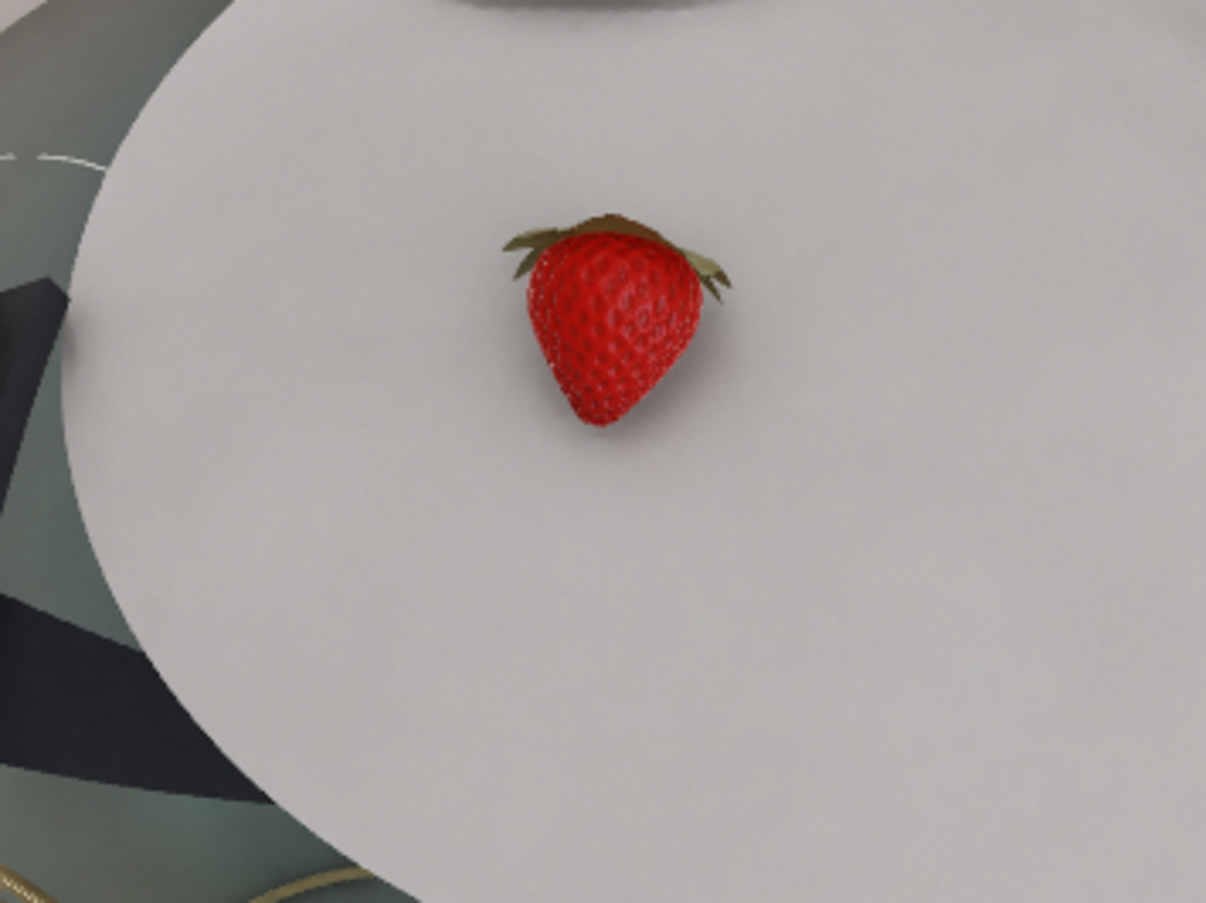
estimated width of the red strawberry at pixel [609, 283] (centimetres) ... 4
the red strawberry at pixel [609, 283] observed depth (centimetres) ... 13
